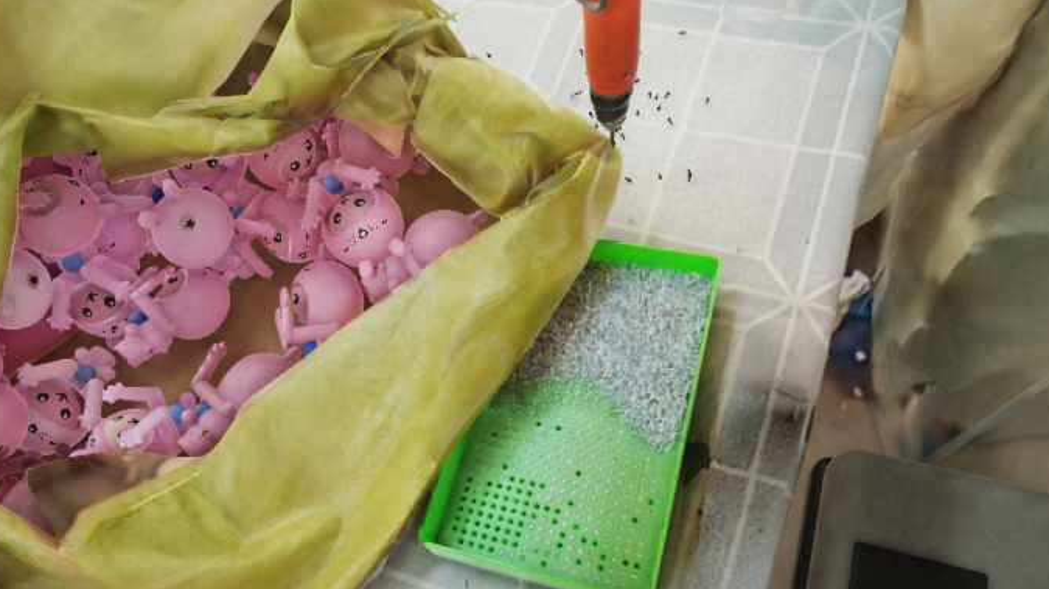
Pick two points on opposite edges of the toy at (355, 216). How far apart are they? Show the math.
Actual size ≈ 5.8 cm
Edge pixels: (327, 250), (379, 188)
Apparent size = √((379 − 327)² + (250 − 188)²) = 81 px
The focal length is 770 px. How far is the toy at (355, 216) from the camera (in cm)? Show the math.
Distance = focal length × actual size / apparent size = 770 × 5.8 / 81 = 55.1 cm
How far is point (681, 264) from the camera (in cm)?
54.9
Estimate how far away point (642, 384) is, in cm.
52.2
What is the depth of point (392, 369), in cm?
49.4
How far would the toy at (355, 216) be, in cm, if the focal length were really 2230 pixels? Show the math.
Distance = focal length × actual size / apparent size = 2230 × 5.8 / 81 = 159.7 cm
